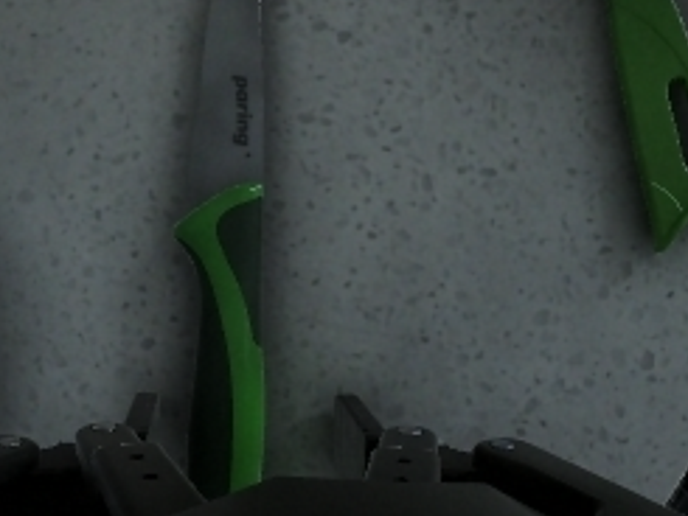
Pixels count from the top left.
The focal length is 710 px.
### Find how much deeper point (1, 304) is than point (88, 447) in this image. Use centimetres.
7.3

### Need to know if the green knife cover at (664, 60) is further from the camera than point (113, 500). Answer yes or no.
yes

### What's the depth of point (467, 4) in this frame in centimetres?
18.5

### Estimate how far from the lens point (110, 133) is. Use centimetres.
18.9

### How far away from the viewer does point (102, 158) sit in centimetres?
18.9

